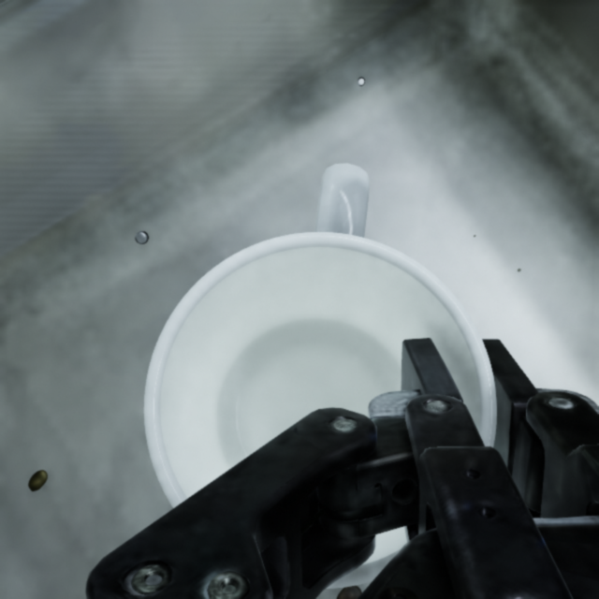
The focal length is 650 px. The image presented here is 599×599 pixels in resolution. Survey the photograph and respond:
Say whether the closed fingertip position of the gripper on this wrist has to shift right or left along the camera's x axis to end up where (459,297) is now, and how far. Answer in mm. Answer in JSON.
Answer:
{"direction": "right", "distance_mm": 30}

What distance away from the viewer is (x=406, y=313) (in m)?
0.174

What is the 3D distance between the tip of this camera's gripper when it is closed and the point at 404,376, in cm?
1.4

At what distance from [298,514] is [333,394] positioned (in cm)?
12.3

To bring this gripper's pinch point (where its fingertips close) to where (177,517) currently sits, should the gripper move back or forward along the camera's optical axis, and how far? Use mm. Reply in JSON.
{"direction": "back", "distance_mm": 77}

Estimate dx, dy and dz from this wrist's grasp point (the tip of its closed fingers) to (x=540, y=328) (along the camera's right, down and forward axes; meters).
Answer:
(0.064, -0.007, 0.111)

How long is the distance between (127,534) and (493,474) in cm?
21.3

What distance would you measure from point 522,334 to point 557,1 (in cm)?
13.8

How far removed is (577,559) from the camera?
87 millimetres

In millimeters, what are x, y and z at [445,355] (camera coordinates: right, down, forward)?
(37, 14, 165)

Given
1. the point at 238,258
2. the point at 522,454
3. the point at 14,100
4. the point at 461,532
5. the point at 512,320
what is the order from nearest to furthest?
the point at 461,532 → the point at 522,454 → the point at 238,258 → the point at 14,100 → the point at 512,320

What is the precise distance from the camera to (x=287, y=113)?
0.951ft

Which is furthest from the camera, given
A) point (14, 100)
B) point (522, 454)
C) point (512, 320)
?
point (512, 320)

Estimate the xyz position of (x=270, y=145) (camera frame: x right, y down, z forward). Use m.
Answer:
(-0.013, -0.069, 0.293)

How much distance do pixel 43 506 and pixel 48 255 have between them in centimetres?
10.5

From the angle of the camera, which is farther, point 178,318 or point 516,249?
point 516,249

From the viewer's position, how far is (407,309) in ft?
0.561

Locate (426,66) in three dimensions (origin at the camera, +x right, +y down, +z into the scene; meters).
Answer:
(0.059, -0.108, 0.303)

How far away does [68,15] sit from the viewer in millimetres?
182

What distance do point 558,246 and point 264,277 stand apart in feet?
0.563

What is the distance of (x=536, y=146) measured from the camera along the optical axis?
0.967ft

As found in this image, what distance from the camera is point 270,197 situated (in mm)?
294

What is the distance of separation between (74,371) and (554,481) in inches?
8.65

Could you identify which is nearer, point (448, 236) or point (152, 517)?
point (152, 517)

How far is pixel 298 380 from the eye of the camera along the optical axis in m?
0.226

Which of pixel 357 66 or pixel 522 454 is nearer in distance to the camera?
pixel 522 454

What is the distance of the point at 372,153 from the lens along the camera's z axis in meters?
0.297
